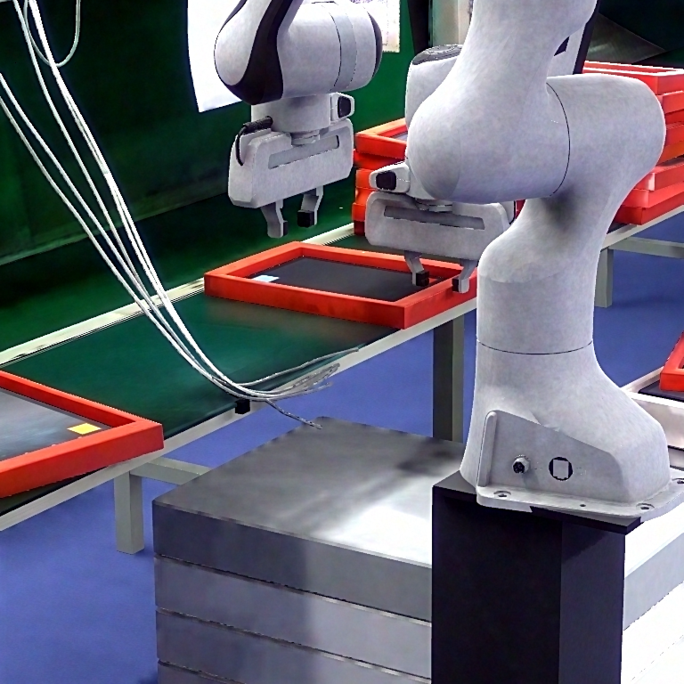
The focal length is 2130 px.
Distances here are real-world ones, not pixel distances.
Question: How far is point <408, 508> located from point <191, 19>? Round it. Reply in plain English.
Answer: Just about 2 ft.

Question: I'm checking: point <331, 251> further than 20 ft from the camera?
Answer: no

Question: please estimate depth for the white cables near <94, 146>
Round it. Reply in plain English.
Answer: 8 ft.

